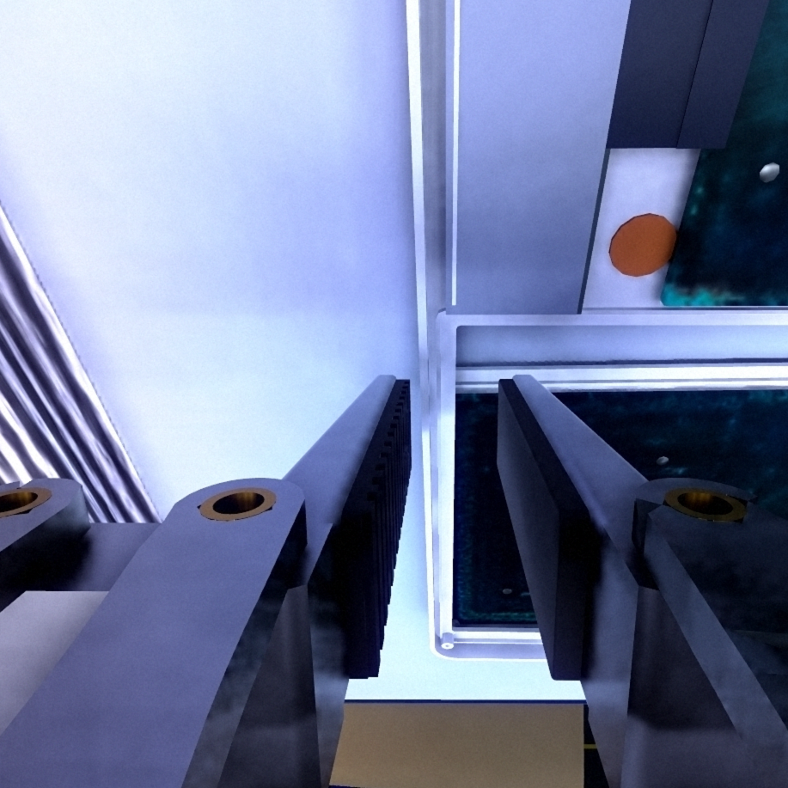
Q: The distance from the gripper fingertips to the surface at [469, 409] is what?
A: 2.6 centimeters
Q: How far must the arm move sideways so the gripper is aligned with the surface at [784, 482]?
A: right by 9.8 centimeters
Q: How far above or below the gripper's pointing line is the surface at [784, 482] in the wrist camera image?
A: down by 2.9 centimeters
Q: How much farther forward along the tool axis is the surface at [784, 482] than the fingertips?
A: 3.7 centimeters
